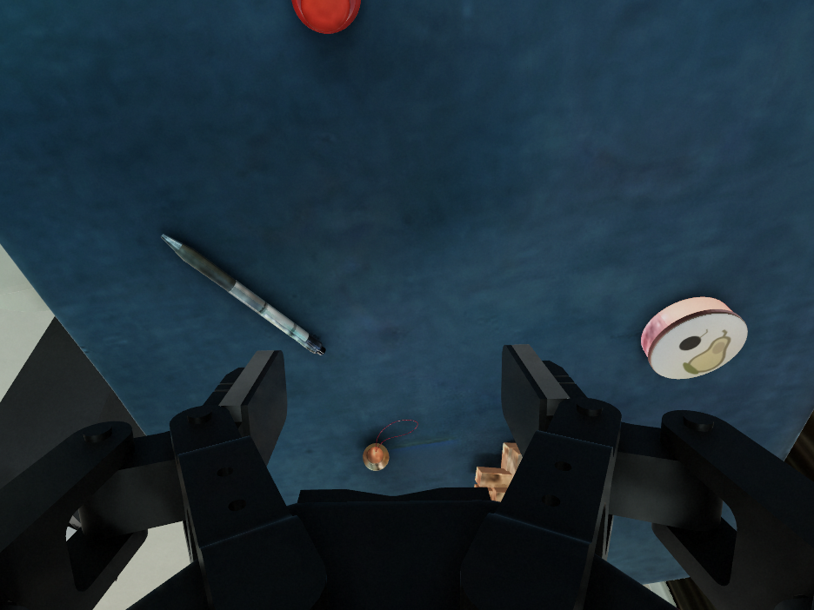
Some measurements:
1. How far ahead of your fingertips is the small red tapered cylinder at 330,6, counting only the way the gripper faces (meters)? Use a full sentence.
Looking down the gripper's axis, the fingertips are behind the small red tapered cylinder at 330,6 by 0.110 meters.
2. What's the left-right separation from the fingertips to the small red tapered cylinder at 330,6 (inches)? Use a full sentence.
To be in line with the small red tapered cylinder at 330,6, the fingertips should slide 1.1 inches to the left.
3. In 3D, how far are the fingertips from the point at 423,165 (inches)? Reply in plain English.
Straight-line range from the fingertips to the point at 423,165: 7.4 inches.
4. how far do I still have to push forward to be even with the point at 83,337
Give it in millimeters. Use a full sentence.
Ignoring sideways offset, the point at 83,337 is ahead of the fingertips along the gripper's axis by 212 millimeters.
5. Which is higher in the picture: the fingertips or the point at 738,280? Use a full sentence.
The point at 738,280 is higher in the picture.
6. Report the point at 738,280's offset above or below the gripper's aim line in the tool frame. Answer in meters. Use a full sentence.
For the arm to point straight at the point at 738,280, its up/down shift in the gripper's frame is 0.026 meters down.
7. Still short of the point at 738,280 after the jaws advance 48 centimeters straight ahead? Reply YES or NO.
NO
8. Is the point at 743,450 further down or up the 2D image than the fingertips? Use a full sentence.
In the 2D image, the point at 743,450 appears further down.
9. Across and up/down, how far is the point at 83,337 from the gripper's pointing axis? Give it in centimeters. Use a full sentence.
To line the gripper up with the point at 83,337 in its own frame, it should move 22.3 centimeters to the left and 6.5 centimeters down.
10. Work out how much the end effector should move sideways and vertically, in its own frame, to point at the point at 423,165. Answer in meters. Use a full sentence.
To center the point at 423,165 on the tool axis, the gripper moves 0.019 meters to the right and 0.058 meters up.
